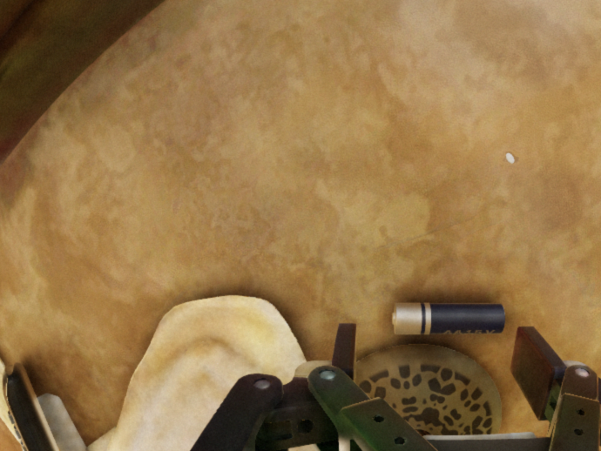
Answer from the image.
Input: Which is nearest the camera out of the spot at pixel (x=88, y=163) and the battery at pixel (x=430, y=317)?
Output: battery at pixel (x=430, y=317)
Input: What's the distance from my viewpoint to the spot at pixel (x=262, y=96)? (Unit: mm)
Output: 179
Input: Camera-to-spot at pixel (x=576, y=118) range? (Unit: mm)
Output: 158
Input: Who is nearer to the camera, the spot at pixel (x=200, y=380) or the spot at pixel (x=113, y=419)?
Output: spot at pixel (x=200, y=380)
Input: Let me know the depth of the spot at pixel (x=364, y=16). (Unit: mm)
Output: 168
